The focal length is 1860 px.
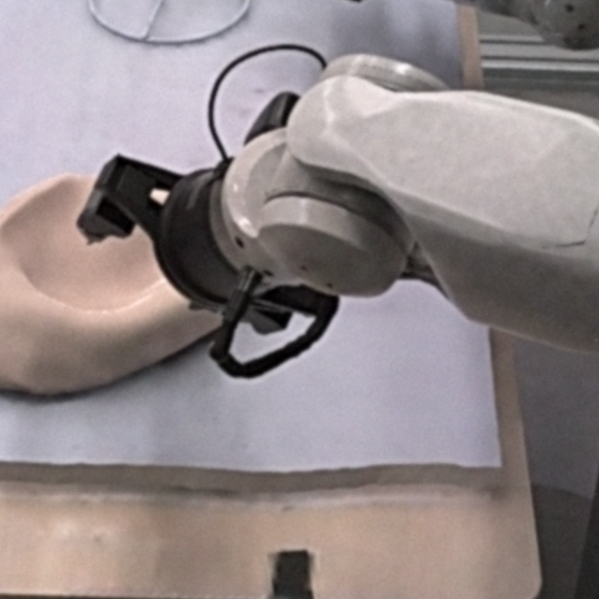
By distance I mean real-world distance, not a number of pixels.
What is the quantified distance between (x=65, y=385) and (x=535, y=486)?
2.857ft

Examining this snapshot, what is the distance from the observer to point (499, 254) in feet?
2.631

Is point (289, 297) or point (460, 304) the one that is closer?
point (460, 304)

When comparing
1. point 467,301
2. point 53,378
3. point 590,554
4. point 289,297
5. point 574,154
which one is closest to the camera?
point 574,154

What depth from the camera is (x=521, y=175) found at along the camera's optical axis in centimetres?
80.3

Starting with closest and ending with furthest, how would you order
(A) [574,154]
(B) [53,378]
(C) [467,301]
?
(A) [574,154], (C) [467,301], (B) [53,378]

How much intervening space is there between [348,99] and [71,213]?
0.488 meters

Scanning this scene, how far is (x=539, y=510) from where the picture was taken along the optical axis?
194.0cm

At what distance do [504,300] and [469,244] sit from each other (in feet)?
0.123

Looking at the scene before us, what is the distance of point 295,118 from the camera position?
86.6 cm

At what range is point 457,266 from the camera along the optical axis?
0.827 m

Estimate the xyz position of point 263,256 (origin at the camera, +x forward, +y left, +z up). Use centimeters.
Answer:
(92.8, 1.8, 2.2)

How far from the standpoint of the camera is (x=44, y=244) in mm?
1291

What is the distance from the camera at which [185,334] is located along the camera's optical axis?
1.221 meters

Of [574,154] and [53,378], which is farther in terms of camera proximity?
[53,378]

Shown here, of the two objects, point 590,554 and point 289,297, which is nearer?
point 289,297

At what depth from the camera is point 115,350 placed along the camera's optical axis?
1200 millimetres

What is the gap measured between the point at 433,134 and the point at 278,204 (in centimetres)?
8.4

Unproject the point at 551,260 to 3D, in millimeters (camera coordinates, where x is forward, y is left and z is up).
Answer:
(792, -106, 16)

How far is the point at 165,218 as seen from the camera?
101.2cm

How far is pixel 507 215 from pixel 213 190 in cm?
21.4

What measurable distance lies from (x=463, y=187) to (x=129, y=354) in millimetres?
443

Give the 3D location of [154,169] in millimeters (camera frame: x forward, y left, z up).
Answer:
(1022, 79, 71)
